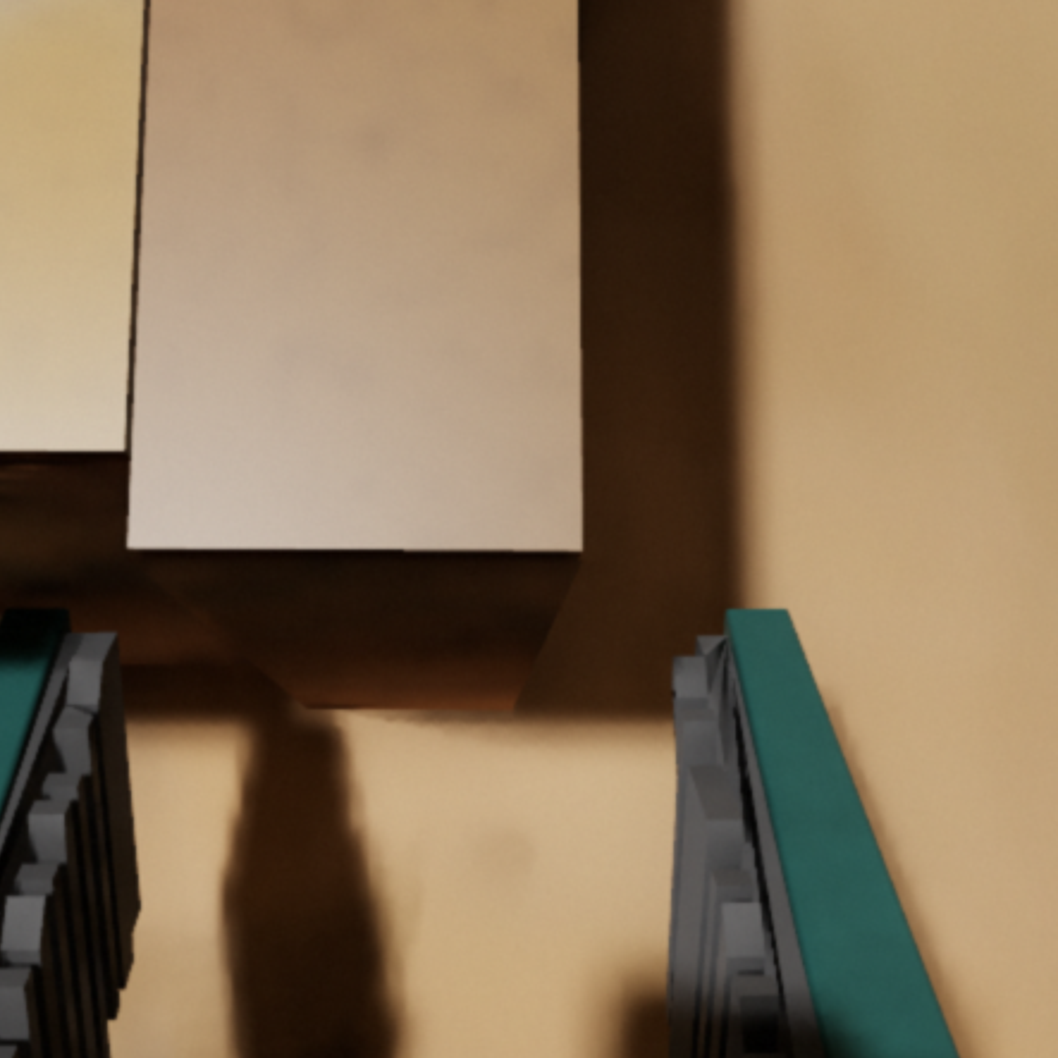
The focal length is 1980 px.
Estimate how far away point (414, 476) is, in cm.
8.3
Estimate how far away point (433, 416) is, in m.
0.083
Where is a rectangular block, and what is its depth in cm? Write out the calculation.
Position in the image: (294, 39)
Edge pixels: (143, 167), (577, 167)
Apparent span = 577 - 143 = 434 px
Physical span: about 1.9 cm
Distance = focal length * physical span / apparent span = 1980 * 1.9 / 434 = 8.7 cm
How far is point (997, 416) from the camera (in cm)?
19.0
